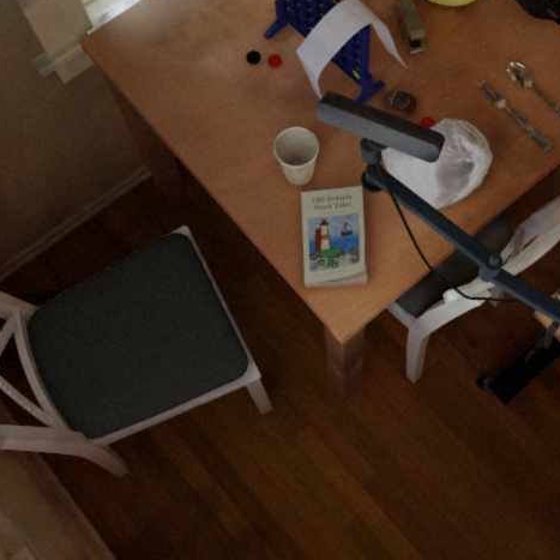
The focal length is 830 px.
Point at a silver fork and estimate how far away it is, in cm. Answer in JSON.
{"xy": [500, 103], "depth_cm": 179.9}
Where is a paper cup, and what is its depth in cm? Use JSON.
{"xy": [295, 151], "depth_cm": 172.0}
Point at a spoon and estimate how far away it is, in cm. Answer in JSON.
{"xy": [513, 67], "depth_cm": 182.7}
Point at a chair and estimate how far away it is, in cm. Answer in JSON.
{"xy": [112, 331], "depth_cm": 187.1}
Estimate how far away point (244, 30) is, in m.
1.853
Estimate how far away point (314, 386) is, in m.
2.339
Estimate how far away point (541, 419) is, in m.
2.321
